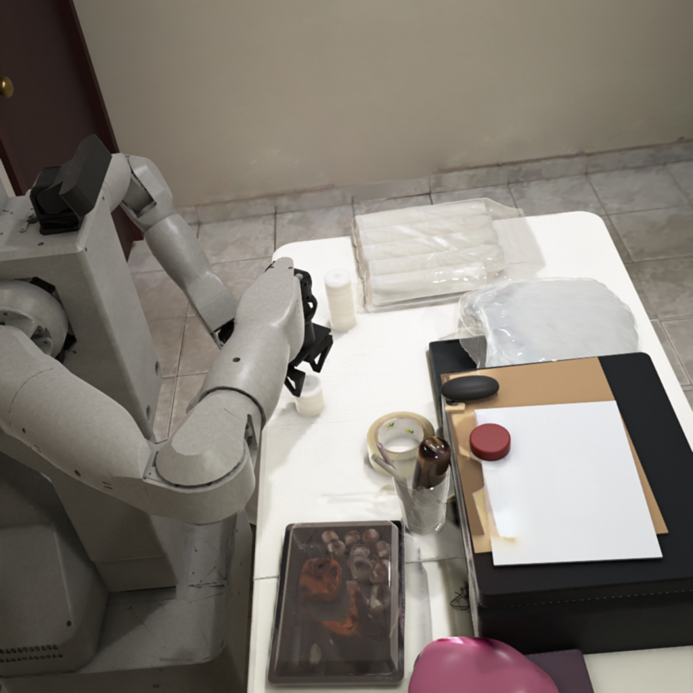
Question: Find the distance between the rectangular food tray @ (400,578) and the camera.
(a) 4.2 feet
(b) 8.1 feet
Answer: a

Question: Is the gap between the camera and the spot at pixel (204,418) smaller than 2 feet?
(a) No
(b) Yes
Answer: a

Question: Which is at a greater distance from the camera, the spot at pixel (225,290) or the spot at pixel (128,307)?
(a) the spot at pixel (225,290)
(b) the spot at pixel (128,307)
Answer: a

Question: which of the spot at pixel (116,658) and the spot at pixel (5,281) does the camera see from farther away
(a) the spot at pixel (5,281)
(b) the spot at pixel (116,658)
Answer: b

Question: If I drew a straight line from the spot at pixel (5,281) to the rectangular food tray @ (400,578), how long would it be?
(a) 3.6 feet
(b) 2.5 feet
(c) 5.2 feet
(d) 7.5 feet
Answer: b

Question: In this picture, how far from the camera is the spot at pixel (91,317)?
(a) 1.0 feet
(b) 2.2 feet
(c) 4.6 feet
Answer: c

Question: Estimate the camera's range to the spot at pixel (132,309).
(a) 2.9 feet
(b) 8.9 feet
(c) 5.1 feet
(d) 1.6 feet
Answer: c

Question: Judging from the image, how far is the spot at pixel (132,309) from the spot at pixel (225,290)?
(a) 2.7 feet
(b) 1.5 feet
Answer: b

